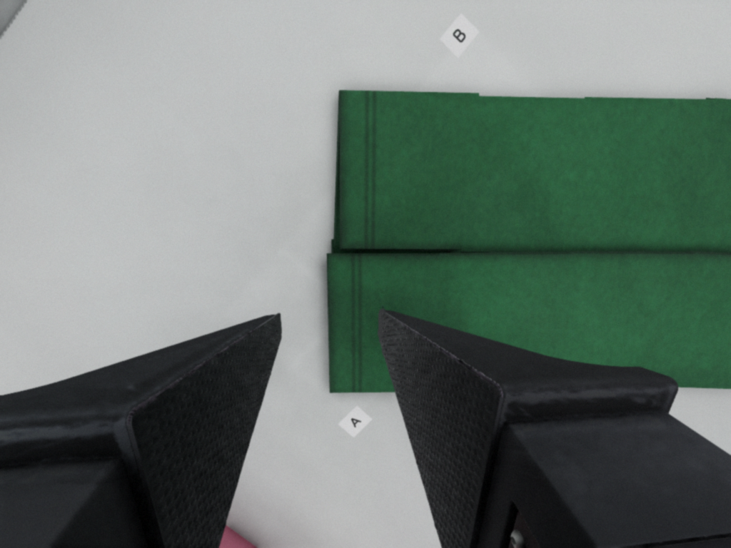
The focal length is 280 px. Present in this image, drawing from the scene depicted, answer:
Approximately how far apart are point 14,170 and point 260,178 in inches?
5.43

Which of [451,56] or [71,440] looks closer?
[71,440]

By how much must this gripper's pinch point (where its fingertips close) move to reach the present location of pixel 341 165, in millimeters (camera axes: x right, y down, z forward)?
(1, -79, 35)

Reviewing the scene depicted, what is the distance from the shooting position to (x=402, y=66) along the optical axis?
15.6 centimetres

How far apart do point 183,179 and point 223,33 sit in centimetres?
8.2

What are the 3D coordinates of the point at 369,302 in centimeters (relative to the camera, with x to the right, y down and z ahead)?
(0.2, 1.7, 16.2)

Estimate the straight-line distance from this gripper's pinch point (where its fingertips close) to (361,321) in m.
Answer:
0.048

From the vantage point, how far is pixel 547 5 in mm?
154

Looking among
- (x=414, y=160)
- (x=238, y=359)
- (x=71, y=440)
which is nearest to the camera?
(x=71, y=440)

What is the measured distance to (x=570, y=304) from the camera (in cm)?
16.3

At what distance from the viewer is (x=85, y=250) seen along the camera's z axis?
164 millimetres

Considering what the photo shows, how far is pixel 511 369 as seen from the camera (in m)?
0.050

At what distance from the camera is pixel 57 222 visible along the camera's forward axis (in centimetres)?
16.2

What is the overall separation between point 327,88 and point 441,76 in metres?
0.065

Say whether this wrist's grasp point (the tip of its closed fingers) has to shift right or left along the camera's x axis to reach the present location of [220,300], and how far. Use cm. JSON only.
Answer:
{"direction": "left", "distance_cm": 7.4}

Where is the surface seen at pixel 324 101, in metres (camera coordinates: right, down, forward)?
(-0.023, -0.097, 0.158)

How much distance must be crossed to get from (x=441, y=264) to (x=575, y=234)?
80 millimetres

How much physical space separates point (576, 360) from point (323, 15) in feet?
0.808

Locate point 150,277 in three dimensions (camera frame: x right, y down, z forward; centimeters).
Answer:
(-12.9, 0.2, 16.7)

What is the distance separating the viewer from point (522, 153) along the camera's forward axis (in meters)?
0.155

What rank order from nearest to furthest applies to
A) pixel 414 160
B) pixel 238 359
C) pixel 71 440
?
pixel 71 440
pixel 238 359
pixel 414 160

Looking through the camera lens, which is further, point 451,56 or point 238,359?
point 451,56

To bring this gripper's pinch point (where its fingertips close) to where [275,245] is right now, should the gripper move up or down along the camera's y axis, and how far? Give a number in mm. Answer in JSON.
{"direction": "up", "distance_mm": 37}

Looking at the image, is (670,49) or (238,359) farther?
(670,49)

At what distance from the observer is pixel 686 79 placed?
16.1 cm

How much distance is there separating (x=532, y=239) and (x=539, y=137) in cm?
5.6

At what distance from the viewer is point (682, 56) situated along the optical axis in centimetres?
15.9
